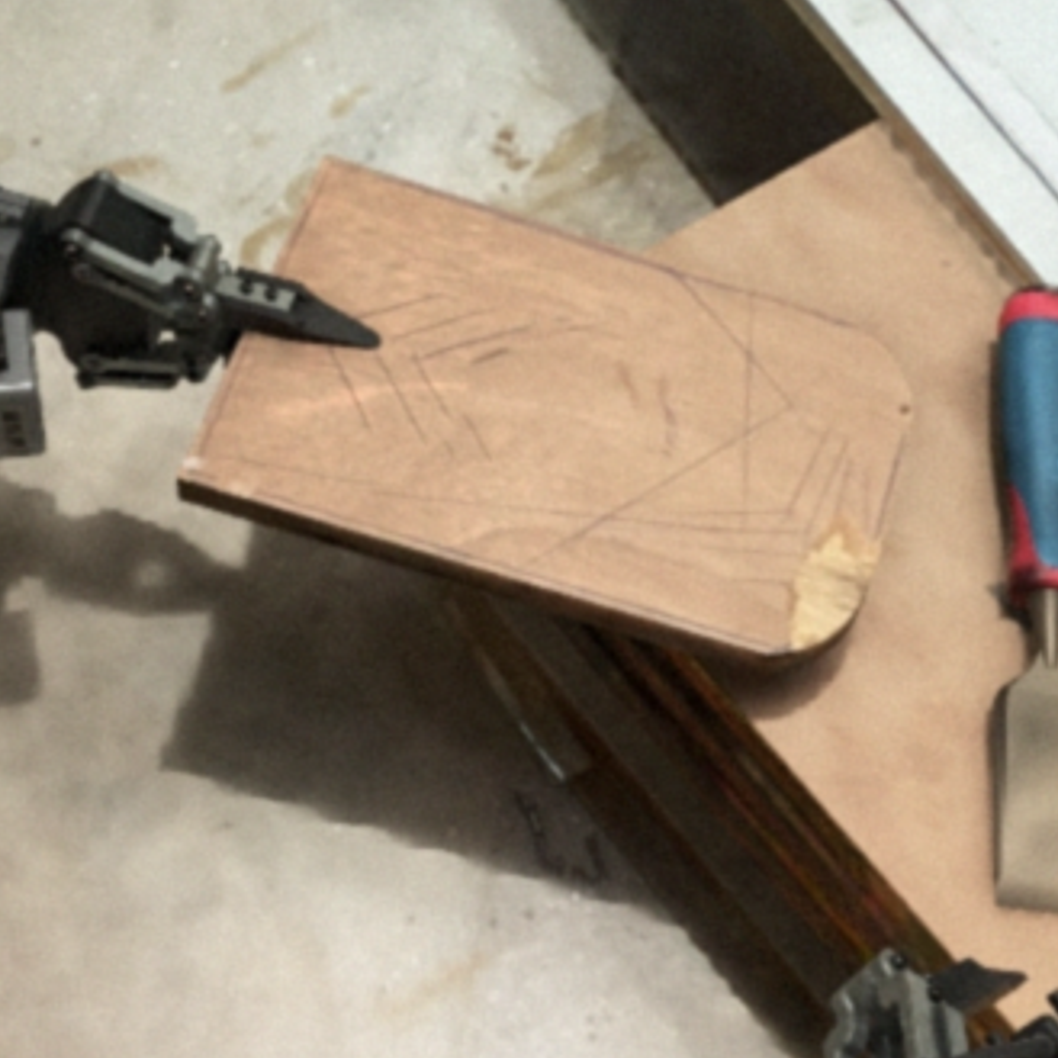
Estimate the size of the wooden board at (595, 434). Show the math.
Actual span ~ 23.3 cm
Endpoints: (298, 341), (886, 526)
Span in the image = sqrt((886 - 298)**2 + (526 - 341)**2) = 616 px
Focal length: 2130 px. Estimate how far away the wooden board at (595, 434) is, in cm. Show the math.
Depth = focal length * actual span / span in the image = 2130 * 23.3 / 616 = 80.6 cm
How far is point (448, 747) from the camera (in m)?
0.921
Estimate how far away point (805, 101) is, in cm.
110.8
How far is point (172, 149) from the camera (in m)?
1.066
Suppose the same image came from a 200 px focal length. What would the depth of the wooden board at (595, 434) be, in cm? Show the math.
Depth = focal length * actual span / span in the image = 200 * 23.3 / 616 = 7.6 cm
